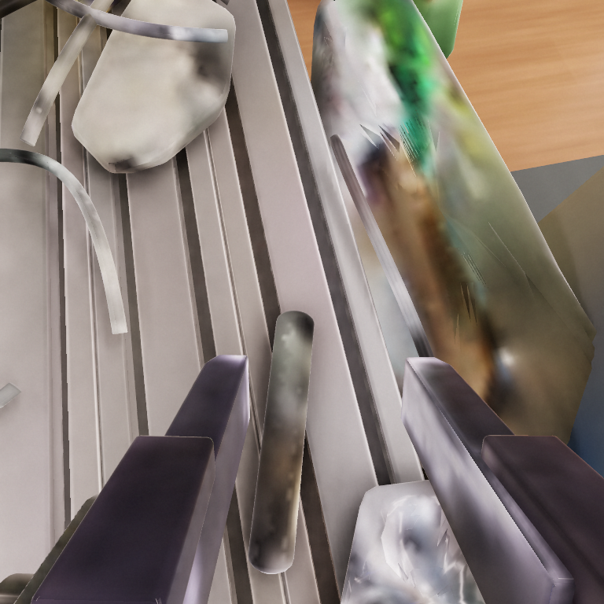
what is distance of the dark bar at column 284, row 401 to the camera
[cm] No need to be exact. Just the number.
14
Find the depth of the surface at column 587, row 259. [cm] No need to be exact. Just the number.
34
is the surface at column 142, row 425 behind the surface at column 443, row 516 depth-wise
Yes.
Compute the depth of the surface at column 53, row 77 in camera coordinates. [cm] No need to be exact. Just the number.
16
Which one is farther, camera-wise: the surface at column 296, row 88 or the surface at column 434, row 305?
surface at column 434, row 305
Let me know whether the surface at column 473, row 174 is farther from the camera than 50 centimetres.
No.
